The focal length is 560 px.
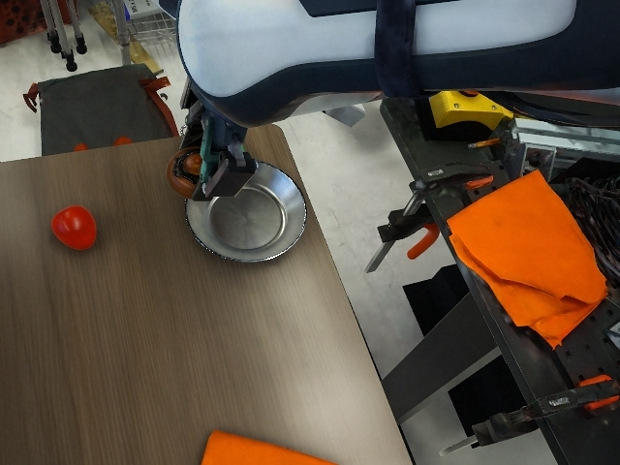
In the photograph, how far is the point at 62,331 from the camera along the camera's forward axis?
55.0 centimetres

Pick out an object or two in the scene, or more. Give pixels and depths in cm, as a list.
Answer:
- clamp (420, 214): 69.3 cm
- black cables (614, 226): 61.0 cm
- orange folded cloth (559, 287): 58.7 cm
- red round fruit (76, 235): 57.1 cm

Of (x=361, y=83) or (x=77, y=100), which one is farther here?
(x=77, y=100)

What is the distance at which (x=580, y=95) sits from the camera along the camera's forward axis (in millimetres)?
216

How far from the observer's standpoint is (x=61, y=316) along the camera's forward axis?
55.7 centimetres

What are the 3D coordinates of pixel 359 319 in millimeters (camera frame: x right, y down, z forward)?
(124, 215, 1386)

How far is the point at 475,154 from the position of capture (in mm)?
703

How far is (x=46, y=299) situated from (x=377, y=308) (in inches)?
37.79

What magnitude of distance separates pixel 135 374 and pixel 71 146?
956 mm

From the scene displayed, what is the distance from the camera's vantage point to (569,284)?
1.931 feet

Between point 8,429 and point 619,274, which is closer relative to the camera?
point 8,429

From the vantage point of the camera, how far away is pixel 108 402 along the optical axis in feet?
1.721

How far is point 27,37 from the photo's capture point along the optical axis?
1.656m

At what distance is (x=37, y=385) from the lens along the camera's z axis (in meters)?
0.521

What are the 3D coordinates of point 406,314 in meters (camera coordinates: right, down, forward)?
(0.244, 0.208, 1.415)

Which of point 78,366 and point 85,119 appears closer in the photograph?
point 78,366

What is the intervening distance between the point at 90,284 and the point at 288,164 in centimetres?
27.3

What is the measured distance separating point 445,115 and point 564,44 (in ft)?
1.576
